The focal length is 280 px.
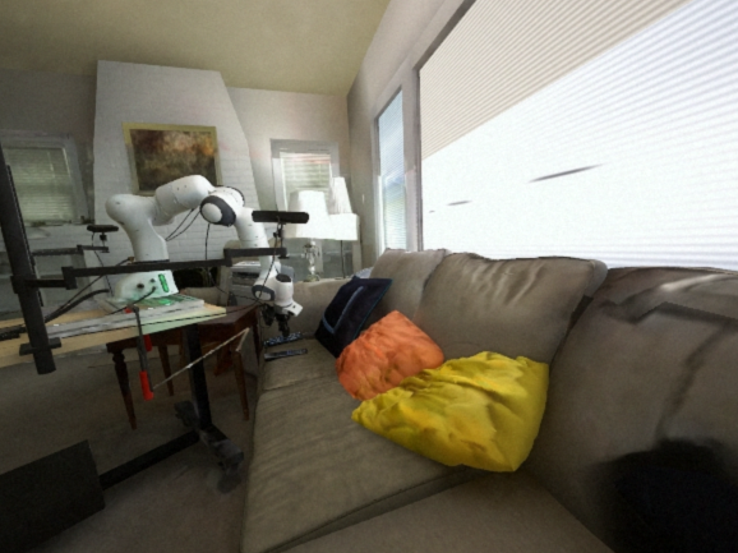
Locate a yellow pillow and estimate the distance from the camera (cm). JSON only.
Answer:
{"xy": [504, 423], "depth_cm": 49.3}

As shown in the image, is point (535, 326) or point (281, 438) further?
point (281, 438)

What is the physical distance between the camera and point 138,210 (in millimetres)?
1000

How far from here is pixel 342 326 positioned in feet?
3.90

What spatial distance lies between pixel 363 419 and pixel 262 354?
871mm

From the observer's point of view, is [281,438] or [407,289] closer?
[281,438]

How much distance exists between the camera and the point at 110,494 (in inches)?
40.44

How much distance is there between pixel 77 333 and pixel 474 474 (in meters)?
1.10

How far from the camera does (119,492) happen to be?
1038 mm

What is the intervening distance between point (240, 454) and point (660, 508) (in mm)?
1231

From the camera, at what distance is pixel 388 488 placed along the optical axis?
502mm

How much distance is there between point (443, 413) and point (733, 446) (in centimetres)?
36.5

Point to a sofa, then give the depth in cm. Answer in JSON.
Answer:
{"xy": [355, 466], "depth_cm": 54.7}

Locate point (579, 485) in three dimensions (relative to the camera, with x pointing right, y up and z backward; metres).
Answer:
(0.348, -0.353, -0.461)

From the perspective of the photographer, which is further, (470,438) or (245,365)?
(245,365)

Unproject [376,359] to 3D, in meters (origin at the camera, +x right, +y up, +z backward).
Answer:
(0.019, -0.276, -0.884)

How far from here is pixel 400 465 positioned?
0.55 meters

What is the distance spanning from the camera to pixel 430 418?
0.57 m

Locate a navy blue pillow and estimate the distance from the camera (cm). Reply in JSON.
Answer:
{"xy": [354, 294], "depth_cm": 125.3}

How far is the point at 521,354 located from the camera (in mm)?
626
